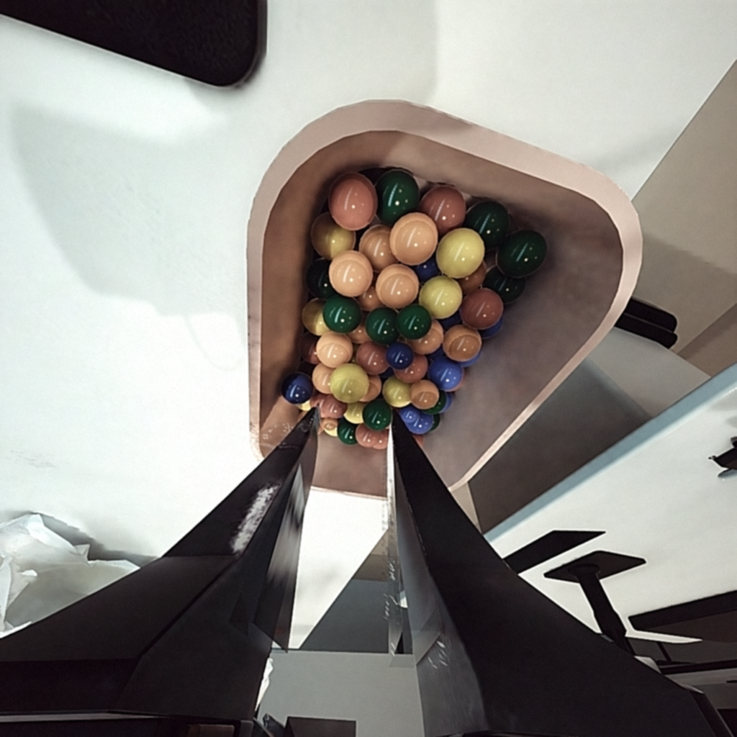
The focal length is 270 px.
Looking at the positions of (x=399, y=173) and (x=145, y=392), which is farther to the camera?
(x=145, y=392)

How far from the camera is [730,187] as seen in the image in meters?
0.738

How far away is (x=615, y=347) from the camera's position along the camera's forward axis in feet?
1.988

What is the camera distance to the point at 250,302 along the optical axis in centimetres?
8.6

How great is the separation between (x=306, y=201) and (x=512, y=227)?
0.086 meters

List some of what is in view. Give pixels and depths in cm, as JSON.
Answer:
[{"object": "brownish-red ball", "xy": [485, 314], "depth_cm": 10.9}, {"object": "green ball", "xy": [518, 260], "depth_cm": 9.9}, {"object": "yellow ball", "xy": [341, 382], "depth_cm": 11.8}, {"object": "blue ball", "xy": [304, 391], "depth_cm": 13.2}, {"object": "glossy ball", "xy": [465, 344], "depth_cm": 11.9}]

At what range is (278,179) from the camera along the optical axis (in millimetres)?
66

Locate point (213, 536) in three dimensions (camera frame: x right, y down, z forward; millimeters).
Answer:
(-34, 37, 59)

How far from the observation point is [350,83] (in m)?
0.092

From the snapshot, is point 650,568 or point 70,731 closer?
point 70,731

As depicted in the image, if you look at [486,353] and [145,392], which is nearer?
[486,353]

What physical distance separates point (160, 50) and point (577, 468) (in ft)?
1.955

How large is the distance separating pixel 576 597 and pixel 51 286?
79.2 centimetres

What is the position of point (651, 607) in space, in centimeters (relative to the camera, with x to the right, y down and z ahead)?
(53.7, 45.3, 51.3)

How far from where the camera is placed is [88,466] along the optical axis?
0.765 ft

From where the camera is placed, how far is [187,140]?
101 millimetres

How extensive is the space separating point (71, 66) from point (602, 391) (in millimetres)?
600

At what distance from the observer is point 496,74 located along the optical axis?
0.299 ft
